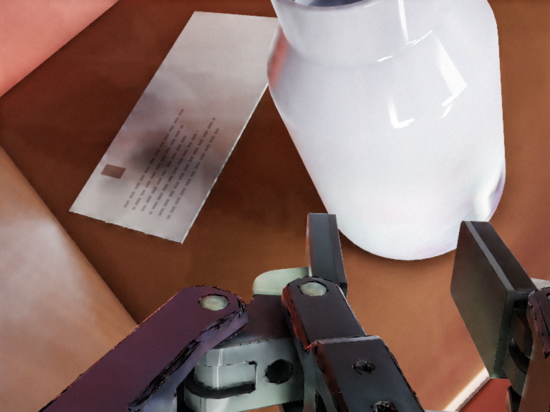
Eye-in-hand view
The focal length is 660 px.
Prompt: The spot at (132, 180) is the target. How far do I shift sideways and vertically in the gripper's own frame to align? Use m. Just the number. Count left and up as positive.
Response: (+0.116, -0.058)

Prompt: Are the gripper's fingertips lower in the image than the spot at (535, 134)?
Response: yes

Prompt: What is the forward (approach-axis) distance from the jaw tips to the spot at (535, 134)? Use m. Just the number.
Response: 0.159

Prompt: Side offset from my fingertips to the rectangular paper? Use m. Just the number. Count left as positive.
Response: +0.093

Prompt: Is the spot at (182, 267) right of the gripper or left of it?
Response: left

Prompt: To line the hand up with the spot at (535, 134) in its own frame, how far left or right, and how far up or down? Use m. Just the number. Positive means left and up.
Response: (-0.096, -0.014)

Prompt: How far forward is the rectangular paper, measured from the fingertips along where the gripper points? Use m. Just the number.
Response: 0.241

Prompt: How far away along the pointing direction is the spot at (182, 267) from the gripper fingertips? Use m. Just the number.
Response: 0.156

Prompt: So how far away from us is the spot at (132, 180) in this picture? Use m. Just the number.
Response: 0.391

